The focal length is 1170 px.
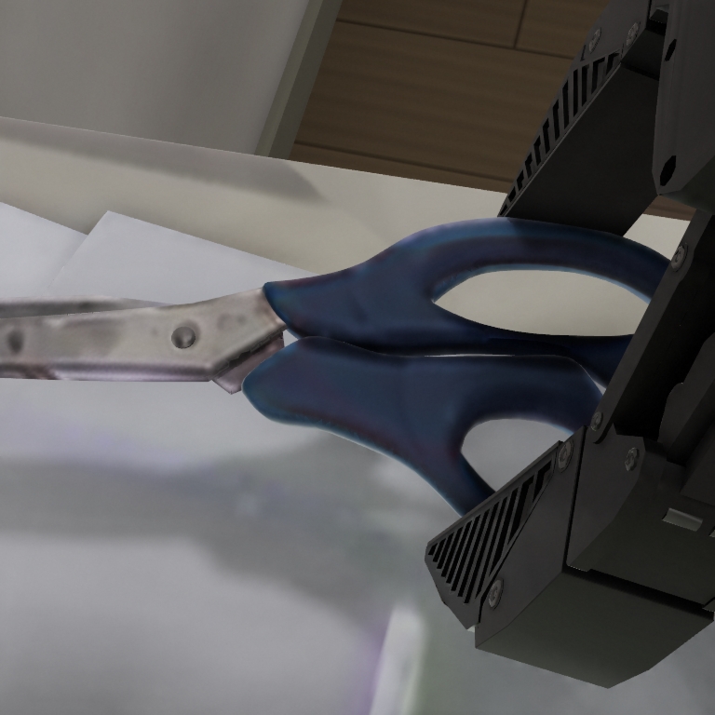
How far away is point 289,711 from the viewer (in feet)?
0.95

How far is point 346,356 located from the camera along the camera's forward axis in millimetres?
259

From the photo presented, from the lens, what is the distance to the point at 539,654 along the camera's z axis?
0.623 ft

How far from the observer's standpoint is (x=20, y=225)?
1.206 feet

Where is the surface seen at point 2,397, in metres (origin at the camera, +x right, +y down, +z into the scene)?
(-0.103, 0.012, 0.337)

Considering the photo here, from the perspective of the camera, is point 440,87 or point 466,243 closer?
point 466,243

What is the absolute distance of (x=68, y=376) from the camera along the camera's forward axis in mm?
264

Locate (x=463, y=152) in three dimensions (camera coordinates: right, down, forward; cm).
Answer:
(12.3, -23.8, 135.2)

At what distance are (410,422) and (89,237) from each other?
15.5cm

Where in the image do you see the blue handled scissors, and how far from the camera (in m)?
(345, 317), 0.264 m

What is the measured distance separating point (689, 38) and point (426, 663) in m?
0.19

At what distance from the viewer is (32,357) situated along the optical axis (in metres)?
0.27

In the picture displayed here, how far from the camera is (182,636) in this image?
0.30m

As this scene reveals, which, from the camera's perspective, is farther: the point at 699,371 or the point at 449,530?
the point at 449,530

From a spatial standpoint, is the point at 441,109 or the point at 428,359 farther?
the point at 441,109

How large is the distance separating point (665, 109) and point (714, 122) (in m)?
0.02

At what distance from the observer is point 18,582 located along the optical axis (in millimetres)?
310

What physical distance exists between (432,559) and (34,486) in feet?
0.45
